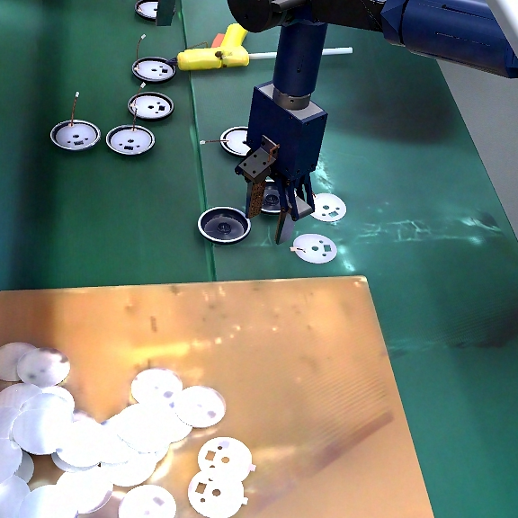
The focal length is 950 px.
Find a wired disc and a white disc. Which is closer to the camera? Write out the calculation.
Wired disc: pixel (304, 249), depth: about 115.6 cm
White disc: pixel (169, 382), depth: about 101.0 cm
Compare the depths: 101.0 < 115.6
Answer: white disc
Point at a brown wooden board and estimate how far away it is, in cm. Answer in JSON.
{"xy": [284, 357], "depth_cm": 105.9}
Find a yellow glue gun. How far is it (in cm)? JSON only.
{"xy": [237, 33], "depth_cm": 149.9}
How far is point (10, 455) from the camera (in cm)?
90.6
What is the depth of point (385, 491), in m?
0.95
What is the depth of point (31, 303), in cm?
106.7
